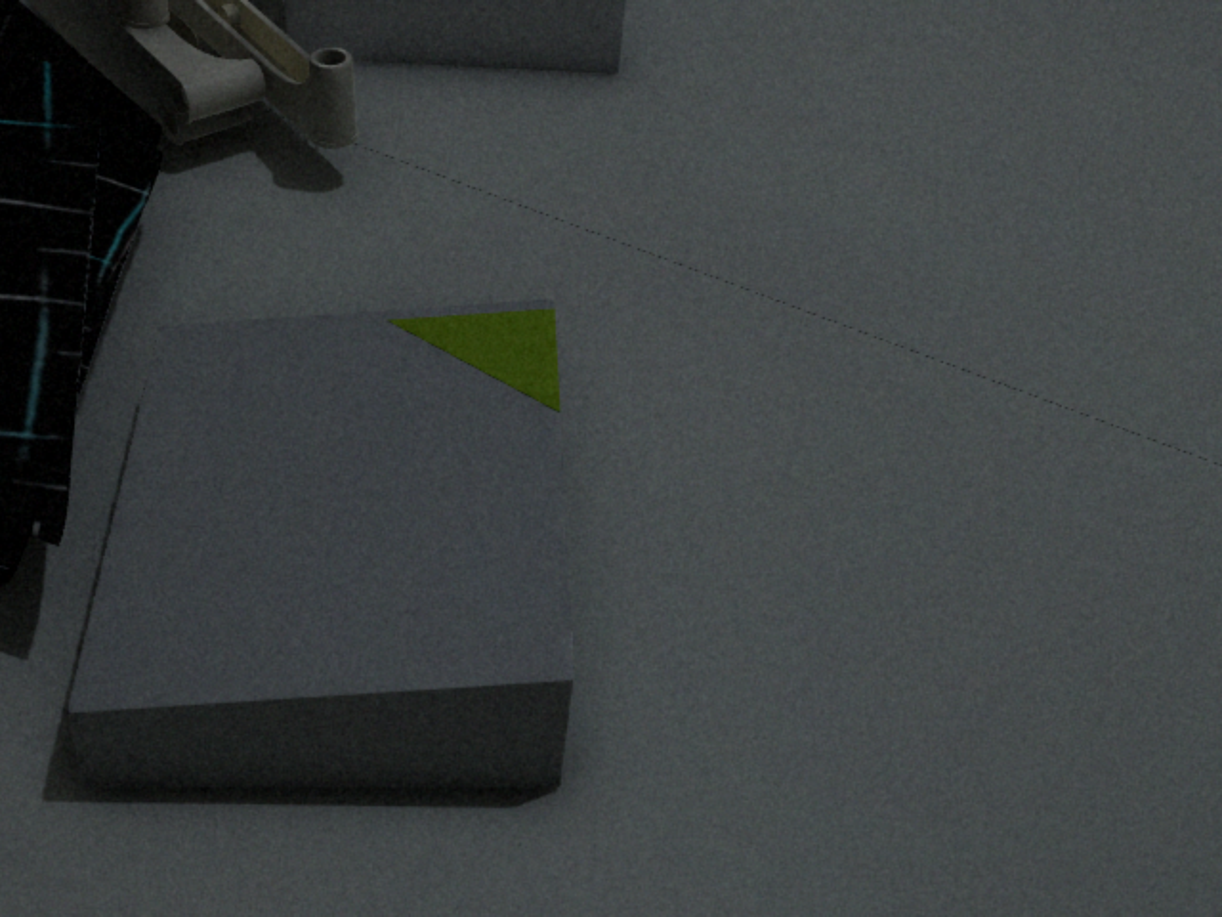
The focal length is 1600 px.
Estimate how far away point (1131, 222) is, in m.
0.593
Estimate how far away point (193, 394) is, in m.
0.448
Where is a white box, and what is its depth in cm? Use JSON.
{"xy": [380, 484], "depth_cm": 41.7}
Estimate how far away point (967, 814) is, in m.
0.395
